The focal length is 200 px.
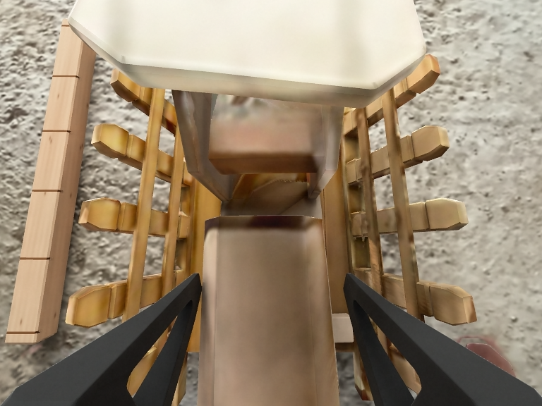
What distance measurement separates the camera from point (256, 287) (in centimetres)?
11.1

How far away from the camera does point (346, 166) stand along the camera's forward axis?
22.9cm

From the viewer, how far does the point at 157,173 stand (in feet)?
0.643

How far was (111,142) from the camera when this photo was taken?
0.508ft

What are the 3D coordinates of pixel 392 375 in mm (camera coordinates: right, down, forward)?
(55, 78, 92)

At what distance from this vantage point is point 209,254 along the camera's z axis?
12.5cm

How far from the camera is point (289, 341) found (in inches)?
4.15

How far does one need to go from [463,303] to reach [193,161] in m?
0.190

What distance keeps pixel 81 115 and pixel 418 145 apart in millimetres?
399

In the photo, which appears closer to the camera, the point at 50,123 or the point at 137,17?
the point at 137,17

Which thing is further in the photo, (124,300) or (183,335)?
(124,300)

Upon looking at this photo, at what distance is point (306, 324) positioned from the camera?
10.7cm

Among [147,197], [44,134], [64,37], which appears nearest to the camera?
[147,197]

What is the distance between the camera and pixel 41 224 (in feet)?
0.797

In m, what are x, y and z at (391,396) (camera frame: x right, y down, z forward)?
(0.052, 0.083, 0.088)

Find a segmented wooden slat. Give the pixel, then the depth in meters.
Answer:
(39,291), 0.232 meters

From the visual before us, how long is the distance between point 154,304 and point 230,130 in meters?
0.108

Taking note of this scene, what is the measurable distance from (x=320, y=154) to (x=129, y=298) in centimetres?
17.5
